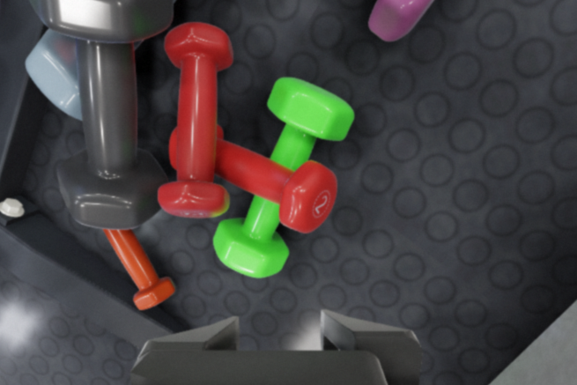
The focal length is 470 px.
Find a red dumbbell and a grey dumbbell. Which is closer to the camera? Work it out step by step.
Red dumbbell: pixel (195, 53), depth: about 35.6 cm
Grey dumbbell: pixel (130, 5), depth: about 27.5 cm
Depths: 27.5 < 35.6
Closer to the camera: grey dumbbell
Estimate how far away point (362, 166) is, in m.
0.399
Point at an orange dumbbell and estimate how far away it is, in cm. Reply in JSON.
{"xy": [142, 272], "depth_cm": 45.3}
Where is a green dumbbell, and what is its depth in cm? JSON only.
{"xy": [322, 110], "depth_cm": 33.3}
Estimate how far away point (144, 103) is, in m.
0.427
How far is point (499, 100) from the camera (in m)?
0.358
